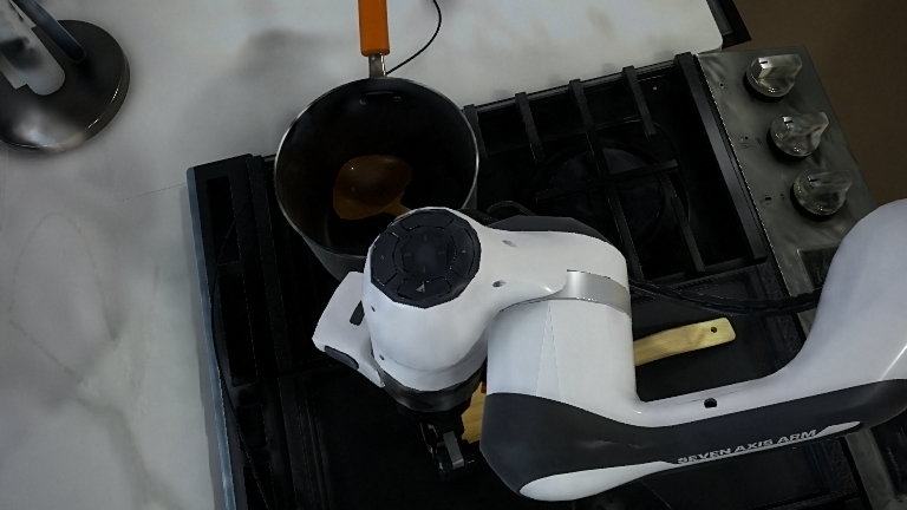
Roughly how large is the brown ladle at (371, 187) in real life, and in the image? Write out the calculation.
Physical size: about 7.8 cm
Endpoints: (334, 187), (408, 187)
Size in the image = 408 - 334 = 74 px
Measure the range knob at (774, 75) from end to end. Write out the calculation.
Physical size: about 5.2 cm
Endpoints: (746, 75), (794, 75)
Size in the image = 794 - 746 = 48 px
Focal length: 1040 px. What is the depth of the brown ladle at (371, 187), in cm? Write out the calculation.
Distance from the camera = focal length * physical size / size in the image = 1040 * 7.8 / 74 = 109.6 cm
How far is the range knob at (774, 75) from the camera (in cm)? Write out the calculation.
Distance from the camera = focal length * physical size / size in the image = 1040 * 5.2 / 48 = 112.7 cm
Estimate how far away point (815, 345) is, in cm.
62.0
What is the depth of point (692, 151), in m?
1.12
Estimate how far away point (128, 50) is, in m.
1.25
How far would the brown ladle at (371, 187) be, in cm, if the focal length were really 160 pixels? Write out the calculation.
Distance from the camera = focal length * physical size / size in the image = 160 * 7.8 / 74 = 16.9 cm
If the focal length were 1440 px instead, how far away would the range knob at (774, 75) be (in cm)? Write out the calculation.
Distance from the camera = focal length * physical size / size in the image = 1440 * 5.2 / 48 = 156.0 cm
